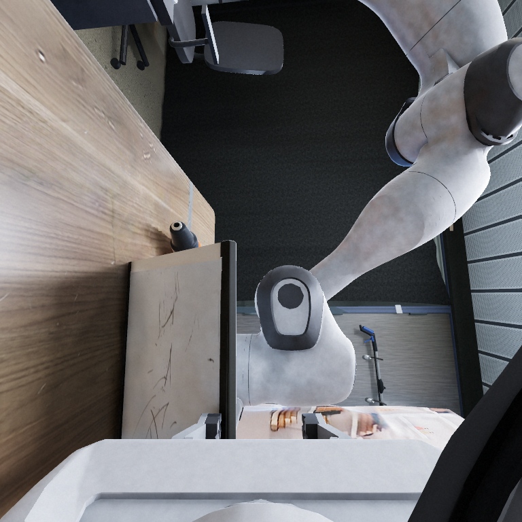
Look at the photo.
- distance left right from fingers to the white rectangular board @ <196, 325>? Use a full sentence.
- The off-center distance of the white rectangular board @ <196, 325> from the gripper centerline is 2.3 inches to the left.
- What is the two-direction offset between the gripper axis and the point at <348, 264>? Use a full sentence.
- In the end effector's frame, pointing the fingers straight at the point at <348, 264> calls for a shift of 6.0 inches to the right and 5.6 inches up.
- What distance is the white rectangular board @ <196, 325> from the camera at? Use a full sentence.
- The camera is separated from the white rectangular board @ <196, 325> by 8.7 inches.
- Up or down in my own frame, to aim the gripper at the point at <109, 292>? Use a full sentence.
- To aim directly at the point at <109, 292>, the end effector must shift, in its own frame, up.
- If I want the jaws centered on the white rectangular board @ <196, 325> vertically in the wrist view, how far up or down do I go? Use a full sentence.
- In the gripper frame, the vertical correction needed to align with the white rectangular board @ <196, 325> is 2.7 inches up.
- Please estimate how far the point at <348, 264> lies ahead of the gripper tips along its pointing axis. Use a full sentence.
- In the pointing direction, the distance still to close between the jaws and the point at <348, 264> is 8.8 inches.
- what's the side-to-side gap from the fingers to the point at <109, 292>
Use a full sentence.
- Seen from the wrist camera, the point at <109, 292> is offset from the fingertips by 7.5 inches to the left.
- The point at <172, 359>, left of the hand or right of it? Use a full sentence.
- The side of the gripper that the point at <172, 359> is on is the left.
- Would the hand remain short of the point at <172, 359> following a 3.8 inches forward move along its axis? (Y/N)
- N.
